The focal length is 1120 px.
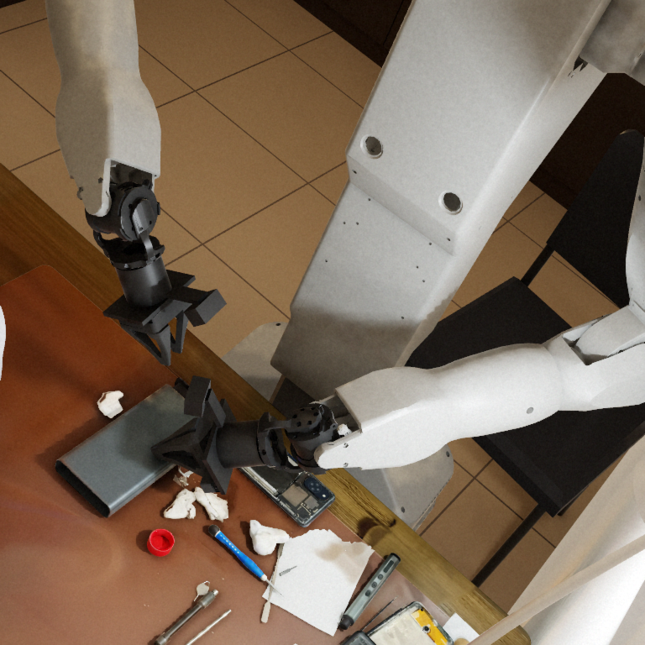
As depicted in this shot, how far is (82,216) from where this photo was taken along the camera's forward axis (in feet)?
9.117

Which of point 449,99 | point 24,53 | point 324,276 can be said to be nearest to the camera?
point 449,99

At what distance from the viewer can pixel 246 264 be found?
286.1cm

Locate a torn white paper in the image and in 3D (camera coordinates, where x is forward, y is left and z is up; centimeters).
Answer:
(332, 579), at (142.8, -1.3, -32.7)

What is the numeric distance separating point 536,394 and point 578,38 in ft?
1.464

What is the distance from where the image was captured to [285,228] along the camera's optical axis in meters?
3.001

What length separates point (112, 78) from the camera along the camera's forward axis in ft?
4.228

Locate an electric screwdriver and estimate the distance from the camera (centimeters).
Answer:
(370, 588), 141.9 centimeters

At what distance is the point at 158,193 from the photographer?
292.6 centimetres

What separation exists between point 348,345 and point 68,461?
1.507 ft

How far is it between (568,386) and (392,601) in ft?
1.166

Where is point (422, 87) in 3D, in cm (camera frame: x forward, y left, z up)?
(129.1, -11.5, 27.1)

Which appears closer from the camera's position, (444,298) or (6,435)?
(6,435)

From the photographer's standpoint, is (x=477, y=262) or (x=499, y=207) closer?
(x=499, y=207)

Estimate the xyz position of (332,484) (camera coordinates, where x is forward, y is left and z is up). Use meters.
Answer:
(1.533, -0.013, -0.222)

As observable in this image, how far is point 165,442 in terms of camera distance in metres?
1.407

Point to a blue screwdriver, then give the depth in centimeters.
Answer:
(257, 571), 138.9 centimeters

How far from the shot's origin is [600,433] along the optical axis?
2213 millimetres

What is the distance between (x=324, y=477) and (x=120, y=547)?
0.311 m

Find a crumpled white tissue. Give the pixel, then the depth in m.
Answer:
(262, 546), 1.406 m

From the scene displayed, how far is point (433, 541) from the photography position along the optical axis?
2.475 m
